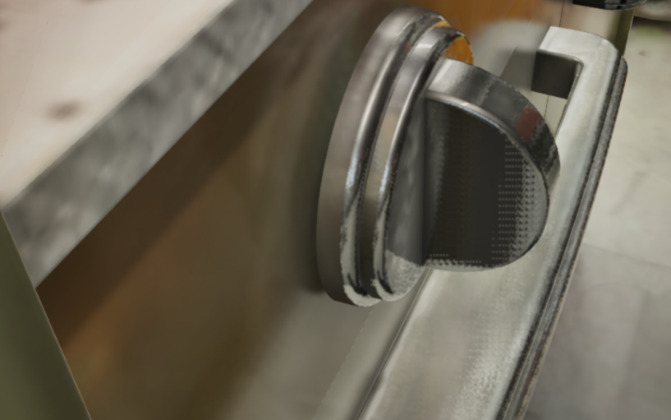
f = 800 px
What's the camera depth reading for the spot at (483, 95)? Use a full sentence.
Seen from the camera, the spot at (483, 95) lies at a depth of 5.0 inches.

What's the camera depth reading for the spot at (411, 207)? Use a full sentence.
Seen from the camera, the spot at (411, 207) lies at a depth of 5.3 inches.

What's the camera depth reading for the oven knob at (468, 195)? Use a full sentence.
Seen from the camera, the oven knob at (468, 195) lies at a depth of 5.4 inches.

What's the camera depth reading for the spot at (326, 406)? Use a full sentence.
Seen from the camera, the spot at (326, 406) lies at a depth of 6.8 inches.

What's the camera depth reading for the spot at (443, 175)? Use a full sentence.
Seen from the camera, the spot at (443, 175) lies at a depth of 5.3 inches.

